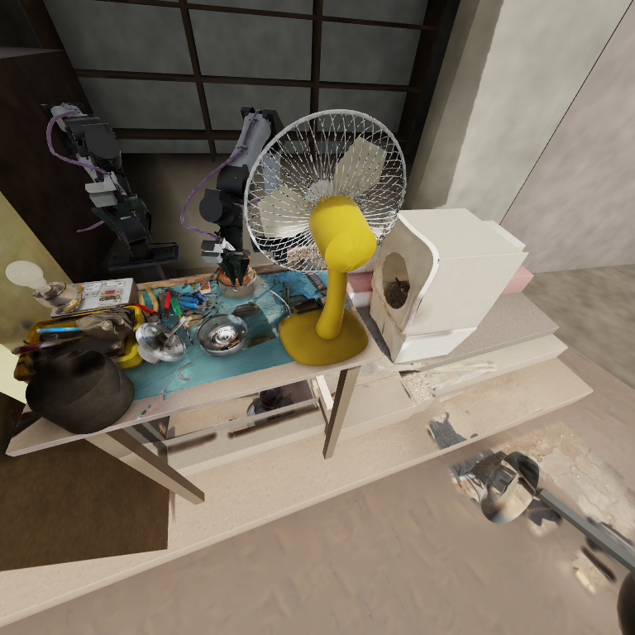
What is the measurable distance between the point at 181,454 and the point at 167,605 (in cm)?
64.9

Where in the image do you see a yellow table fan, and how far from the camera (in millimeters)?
[346, 241], 434 millimeters

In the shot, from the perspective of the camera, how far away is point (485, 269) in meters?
1.261

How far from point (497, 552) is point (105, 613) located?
196.1cm

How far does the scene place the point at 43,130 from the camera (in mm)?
1405

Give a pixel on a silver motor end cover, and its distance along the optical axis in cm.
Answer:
[212,338], 74.9 cm

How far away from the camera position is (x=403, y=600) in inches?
51.09

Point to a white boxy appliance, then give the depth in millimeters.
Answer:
(451, 274), 1230 millimeters

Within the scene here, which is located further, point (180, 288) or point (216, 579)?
point (216, 579)

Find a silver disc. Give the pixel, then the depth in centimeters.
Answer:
(162,348), 64.0 centimeters

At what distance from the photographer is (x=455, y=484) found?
1.652m

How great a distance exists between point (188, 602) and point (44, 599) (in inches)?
22.79

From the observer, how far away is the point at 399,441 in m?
1.627

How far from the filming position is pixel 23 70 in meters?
1.320

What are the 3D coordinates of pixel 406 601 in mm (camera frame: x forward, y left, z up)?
(1296, -434, -1386)

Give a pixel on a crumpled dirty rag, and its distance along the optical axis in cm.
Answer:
(102, 327), 63.9 cm

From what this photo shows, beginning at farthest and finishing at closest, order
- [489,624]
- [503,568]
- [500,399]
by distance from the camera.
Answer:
[500,399], [503,568], [489,624]

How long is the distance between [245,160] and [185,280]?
461 millimetres

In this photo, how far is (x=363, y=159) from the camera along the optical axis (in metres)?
0.470

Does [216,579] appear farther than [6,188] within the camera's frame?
Yes

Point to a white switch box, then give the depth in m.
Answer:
(67, 297), 0.718 m

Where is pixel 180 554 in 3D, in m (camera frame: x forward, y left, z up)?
(1.307, 0.673, -1.166)

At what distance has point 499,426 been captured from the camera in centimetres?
172.6
